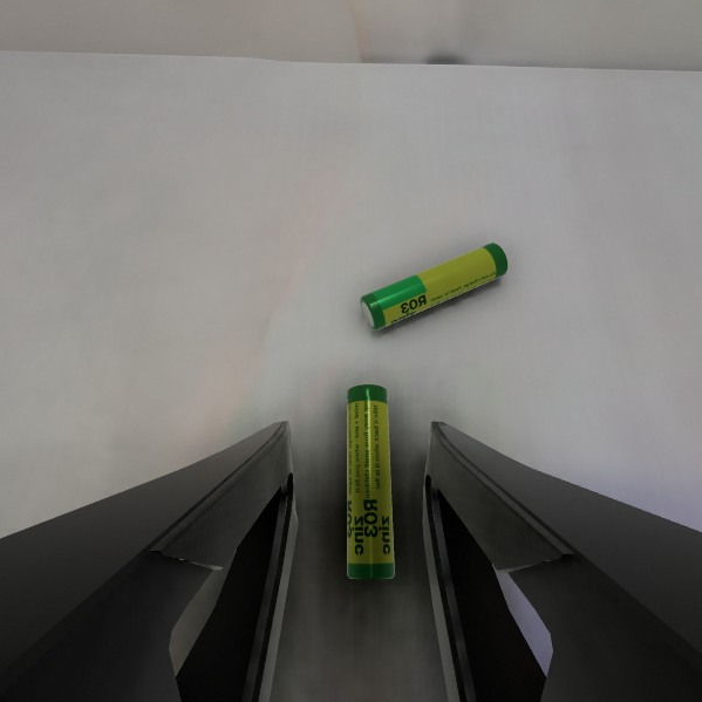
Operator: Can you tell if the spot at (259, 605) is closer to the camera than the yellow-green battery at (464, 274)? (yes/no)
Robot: Yes
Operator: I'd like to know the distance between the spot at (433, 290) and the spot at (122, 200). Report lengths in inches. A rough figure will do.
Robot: The distance is about 4 inches.
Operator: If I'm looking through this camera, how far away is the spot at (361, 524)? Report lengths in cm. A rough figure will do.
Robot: Depth: 9 centimetres.
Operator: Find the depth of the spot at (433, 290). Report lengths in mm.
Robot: Approximately 118 millimetres.
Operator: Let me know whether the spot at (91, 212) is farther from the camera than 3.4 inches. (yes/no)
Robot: Yes
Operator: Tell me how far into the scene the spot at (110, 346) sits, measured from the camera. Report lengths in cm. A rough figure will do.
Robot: The camera is 12 centimetres from the spot at (110, 346).
